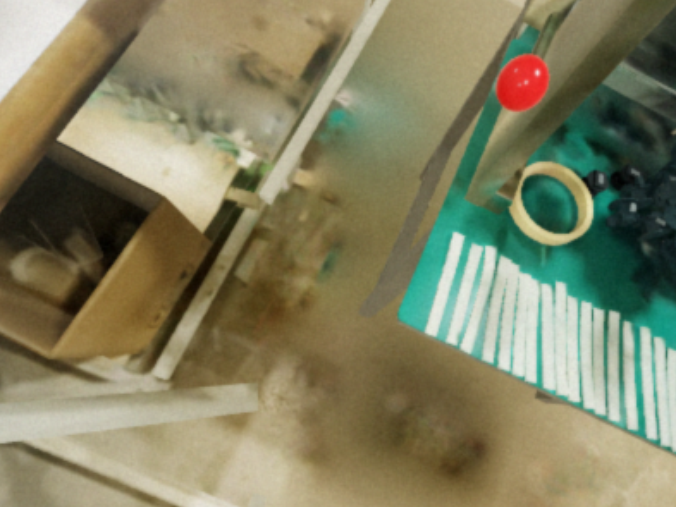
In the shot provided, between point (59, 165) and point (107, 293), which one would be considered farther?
point (59, 165)

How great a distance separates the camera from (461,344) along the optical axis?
0.372 metres

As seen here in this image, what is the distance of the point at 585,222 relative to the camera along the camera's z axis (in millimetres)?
430

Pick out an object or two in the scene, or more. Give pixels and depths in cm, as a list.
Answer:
- beige ring [577,186]: 45.0 cm

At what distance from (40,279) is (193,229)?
329mm

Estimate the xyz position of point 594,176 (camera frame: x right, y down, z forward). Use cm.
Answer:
(31.2, -8.4, 44.8)

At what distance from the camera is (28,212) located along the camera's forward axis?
0.947 m

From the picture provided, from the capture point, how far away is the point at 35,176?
92.7 cm

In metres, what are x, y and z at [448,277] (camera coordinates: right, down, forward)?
(0.121, 0.034, 0.396)

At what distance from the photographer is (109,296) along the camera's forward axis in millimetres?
641

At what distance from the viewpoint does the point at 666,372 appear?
1.281 ft

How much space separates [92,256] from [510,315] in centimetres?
85.9

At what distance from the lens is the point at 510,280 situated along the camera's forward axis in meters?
0.405

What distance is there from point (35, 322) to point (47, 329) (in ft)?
0.093

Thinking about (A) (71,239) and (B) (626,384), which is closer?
(B) (626,384)

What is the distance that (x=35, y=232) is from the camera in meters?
0.934

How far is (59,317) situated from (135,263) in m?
0.302

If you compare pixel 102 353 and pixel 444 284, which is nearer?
pixel 444 284
